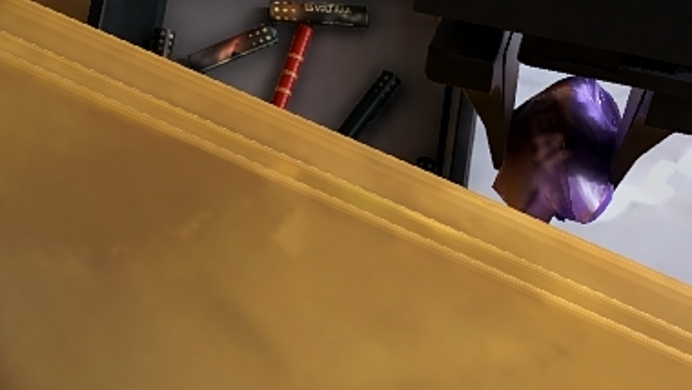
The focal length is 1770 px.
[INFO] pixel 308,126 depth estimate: 360mm
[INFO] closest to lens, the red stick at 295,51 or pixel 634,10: Pixel 634,10
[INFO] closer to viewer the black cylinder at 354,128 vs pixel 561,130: Pixel 561,130
